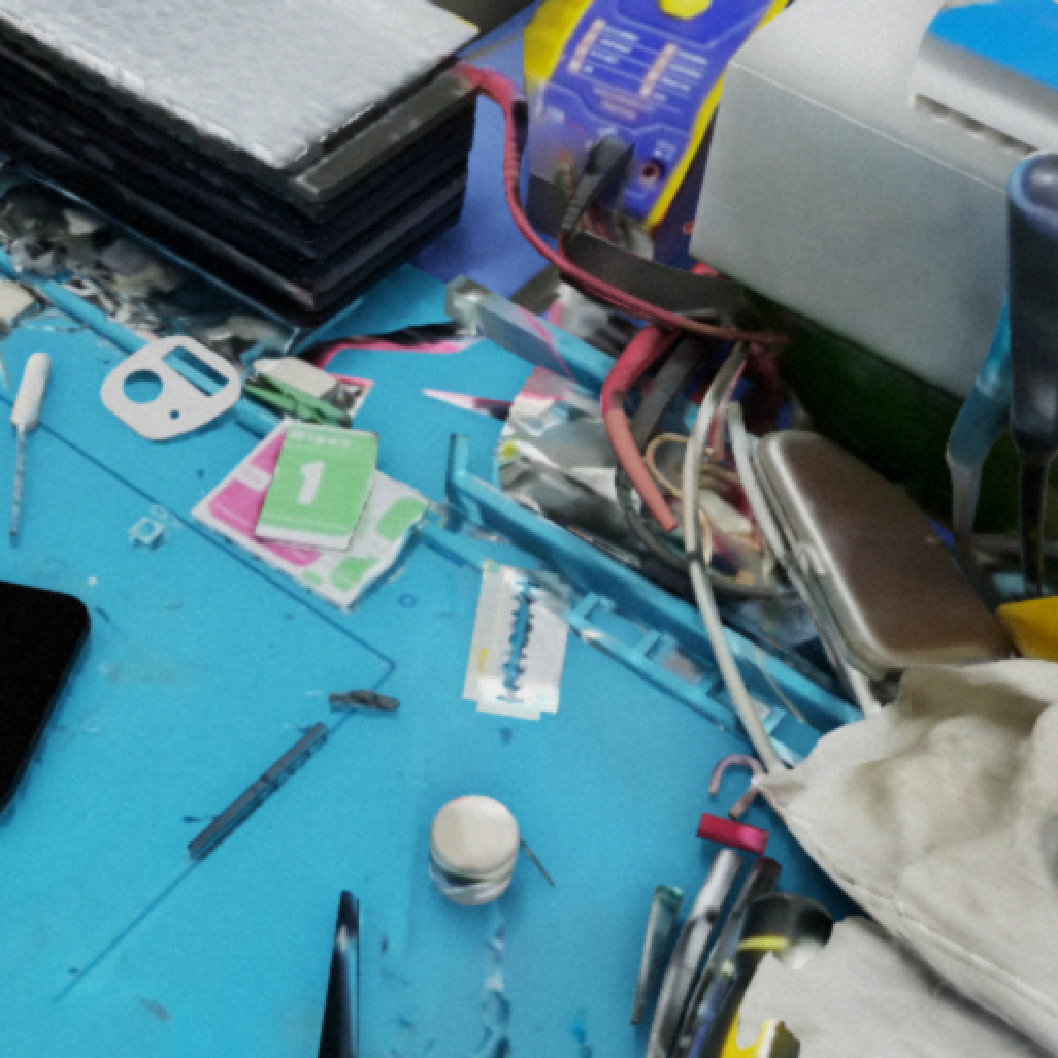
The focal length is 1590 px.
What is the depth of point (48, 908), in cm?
33.1
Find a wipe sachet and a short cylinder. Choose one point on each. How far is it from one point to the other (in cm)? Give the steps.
Wipe sachet: at (295, 510), depth ≈ 39.6 cm
Short cylinder: at (465, 838), depth ≈ 32.8 cm
Difference across the image ≈ 8.3 cm
Depth difference = 39.6 − 32.8 = 6.8 cm
Total distance = √(difference across the image² + depth difference²) = √(8.3² + 6.8²) = 10.7 cm
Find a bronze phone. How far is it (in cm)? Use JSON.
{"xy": [854, 570], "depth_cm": 37.2}
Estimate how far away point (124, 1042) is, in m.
0.314
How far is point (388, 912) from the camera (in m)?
0.335
